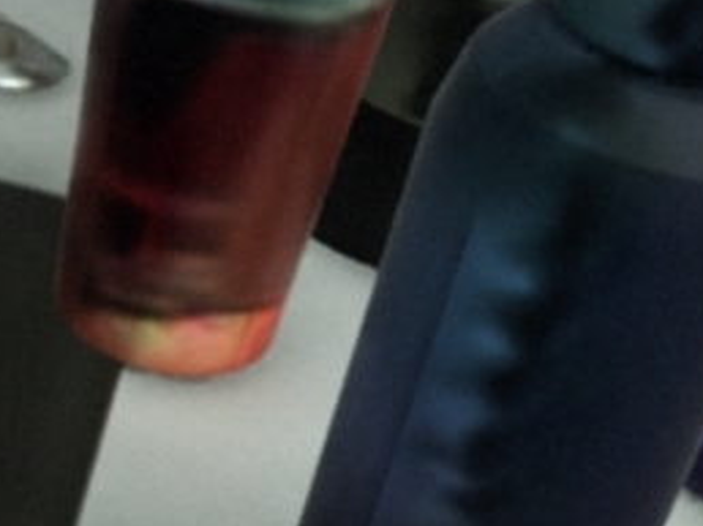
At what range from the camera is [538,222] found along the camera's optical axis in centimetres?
34.1

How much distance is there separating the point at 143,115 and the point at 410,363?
17.3 centimetres

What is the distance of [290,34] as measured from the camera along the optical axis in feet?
1.639

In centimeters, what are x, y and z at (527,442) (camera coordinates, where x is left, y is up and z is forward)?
(-3.2, -3.3, 36.0)

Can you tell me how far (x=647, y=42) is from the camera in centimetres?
33.7

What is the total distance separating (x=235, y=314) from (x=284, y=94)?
0.073m

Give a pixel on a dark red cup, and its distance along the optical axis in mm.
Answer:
(140,241), 536 mm

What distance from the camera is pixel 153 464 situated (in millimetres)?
526

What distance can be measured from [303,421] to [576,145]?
239 millimetres

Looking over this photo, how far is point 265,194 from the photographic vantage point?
529 mm

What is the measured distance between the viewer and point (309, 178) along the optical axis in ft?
1.760

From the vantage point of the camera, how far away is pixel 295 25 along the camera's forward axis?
49.8cm

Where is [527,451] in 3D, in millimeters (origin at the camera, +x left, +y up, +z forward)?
(-32, -35, 360)

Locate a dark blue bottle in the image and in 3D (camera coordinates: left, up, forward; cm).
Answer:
(559,175), at (-3.6, 1.5, 33.8)

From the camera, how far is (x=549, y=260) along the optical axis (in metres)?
0.343
